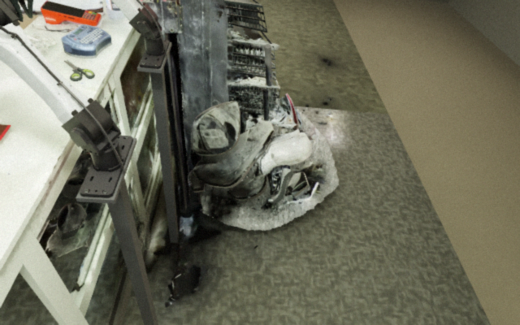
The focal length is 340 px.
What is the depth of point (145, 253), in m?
1.970
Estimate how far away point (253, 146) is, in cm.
191.3
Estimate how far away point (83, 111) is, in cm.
70.3
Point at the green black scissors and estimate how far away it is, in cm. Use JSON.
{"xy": [88, 76], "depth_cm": 109.0}
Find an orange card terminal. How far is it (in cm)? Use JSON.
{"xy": [61, 12], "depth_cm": 130.0}
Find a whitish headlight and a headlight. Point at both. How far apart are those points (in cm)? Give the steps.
Whitish headlight: at (287, 156), depth ≈ 204.6 cm
Headlight: at (211, 135), depth ≈ 160.1 cm
Offset across the image ≈ 40.0 cm
Depth offset = 204.6 - 160.1 = 44.5 cm
Distance = sqrt(offset across the image^2 + depth offset^2) = sqrt(40.0^2 + 44.5^2) = 59.8 cm
